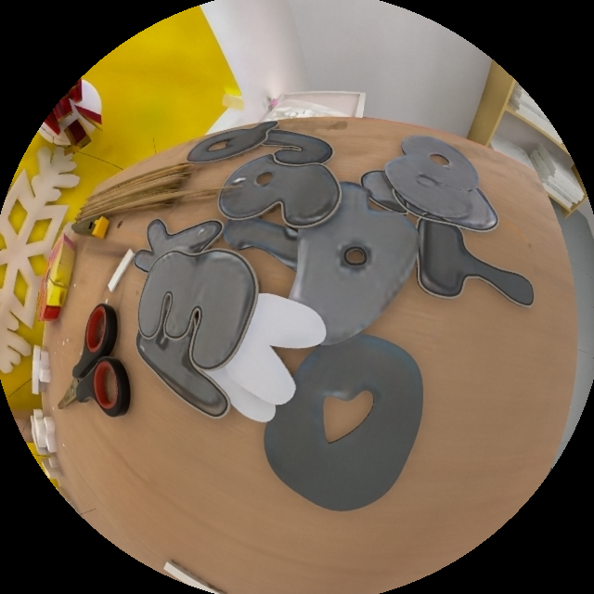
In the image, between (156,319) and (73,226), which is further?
(73,226)

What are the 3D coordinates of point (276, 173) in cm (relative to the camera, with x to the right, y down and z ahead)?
(-1.0, -6.0, 9.0)

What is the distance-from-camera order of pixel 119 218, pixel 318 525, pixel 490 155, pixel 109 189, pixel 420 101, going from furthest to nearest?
pixel 420 101 → pixel 109 189 → pixel 119 218 → pixel 490 155 → pixel 318 525

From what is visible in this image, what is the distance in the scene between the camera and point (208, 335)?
74 millimetres

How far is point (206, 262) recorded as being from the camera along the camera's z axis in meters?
0.083

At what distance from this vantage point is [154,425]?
73 mm

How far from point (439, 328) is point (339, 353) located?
37 mm

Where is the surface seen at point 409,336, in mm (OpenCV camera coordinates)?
(38, 13, 64)

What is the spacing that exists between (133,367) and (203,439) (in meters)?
0.054

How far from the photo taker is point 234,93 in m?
0.432

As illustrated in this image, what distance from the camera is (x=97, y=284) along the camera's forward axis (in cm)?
10.8

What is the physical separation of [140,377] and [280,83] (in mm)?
1191

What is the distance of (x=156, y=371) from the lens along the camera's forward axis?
0.253ft

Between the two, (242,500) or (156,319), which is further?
(156,319)

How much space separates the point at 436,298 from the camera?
0.065 meters

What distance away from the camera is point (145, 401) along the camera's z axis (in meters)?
0.077

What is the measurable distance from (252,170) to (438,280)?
3.92 inches
